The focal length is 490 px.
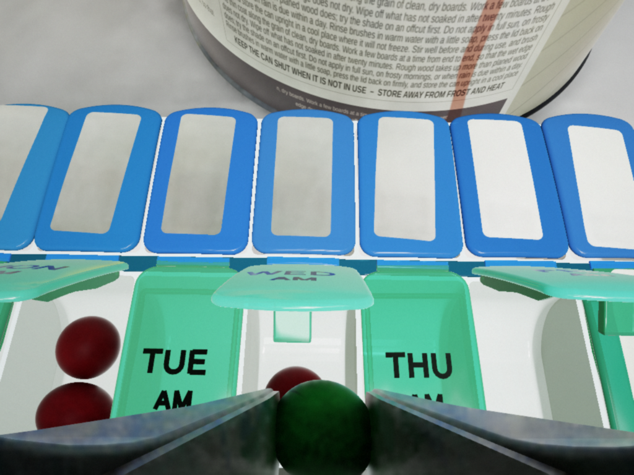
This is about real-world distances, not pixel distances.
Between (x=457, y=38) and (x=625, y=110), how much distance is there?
9.0 cm

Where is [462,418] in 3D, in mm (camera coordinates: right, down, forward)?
(12, 15, 41)

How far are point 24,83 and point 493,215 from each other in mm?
166

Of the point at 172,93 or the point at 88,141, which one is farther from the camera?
the point at 172,93

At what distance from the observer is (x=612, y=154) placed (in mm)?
129

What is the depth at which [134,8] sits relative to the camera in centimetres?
19.1

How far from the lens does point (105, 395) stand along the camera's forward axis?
0.120 m

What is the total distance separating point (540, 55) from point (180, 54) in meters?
0.125

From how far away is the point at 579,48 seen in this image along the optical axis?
0.498 ft

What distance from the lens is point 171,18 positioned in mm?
191

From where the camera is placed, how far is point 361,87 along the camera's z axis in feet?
0.476

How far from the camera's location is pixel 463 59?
0.437 ft

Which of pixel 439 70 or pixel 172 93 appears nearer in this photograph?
pixel 439 70

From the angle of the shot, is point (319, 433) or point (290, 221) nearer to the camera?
point (319, 433)

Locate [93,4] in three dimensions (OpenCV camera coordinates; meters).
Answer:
(-0.089, -0.093, 0.193)

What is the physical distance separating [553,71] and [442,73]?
0.043 metres

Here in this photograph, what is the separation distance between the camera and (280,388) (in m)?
0.116
